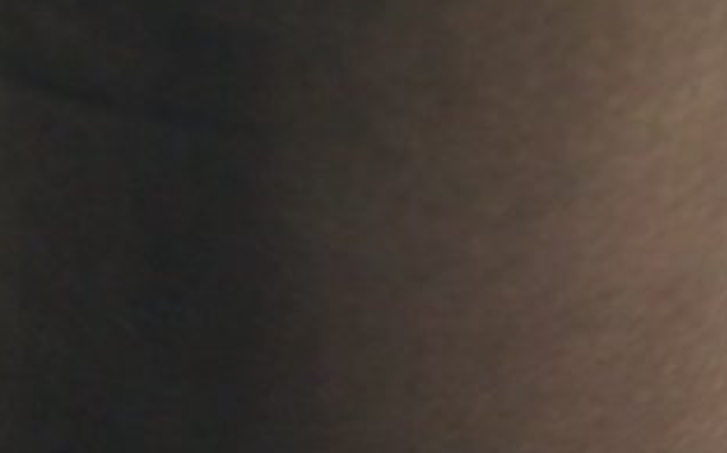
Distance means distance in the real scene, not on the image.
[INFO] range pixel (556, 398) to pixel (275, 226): 1.3 centimeters.
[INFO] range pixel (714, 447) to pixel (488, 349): 1.4 centimeters.
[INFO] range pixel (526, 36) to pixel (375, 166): 0.7 centimeters.
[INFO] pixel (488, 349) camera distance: 6.0 centimeters.
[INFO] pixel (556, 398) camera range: 6.3 centimeters.
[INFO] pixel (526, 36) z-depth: 5.2 centimeters.
